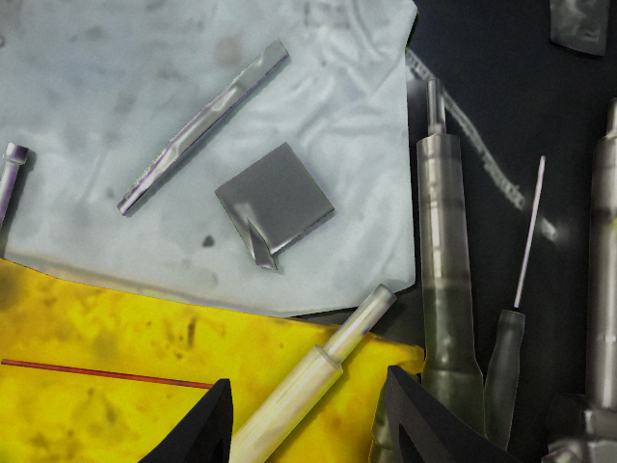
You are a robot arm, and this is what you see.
(1) Where is the red straw left-right relative to the gripper fingers, and how far?
Solution: left: 0.123m
(2) need to line the fingers up with the slim metal rod at <13, 164>, which way, left or right?
Solution: left
(3) In the wrist camera image, what side-to-side and up-down translation aligns the tool tip with the thin metal strip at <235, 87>?
Solution: left: 0.031m, then up: 0.077m
(4) From the fingertips, how would one move along the gripper's axes to arrive at the grey sandpaper square?
Solution: left: 0.018m, then up: 0.033m, then forward: 0.085m
(5) What horizontal-and-vertical displacement aligns the gripper with the cream rod at <277, 417>?
Solution: left: 0.013m, then down: 0.052m
(6) Left/right offset of the stepped metal rod at <450, 352> with respect to the end effector?
Solution: right: 0.061m
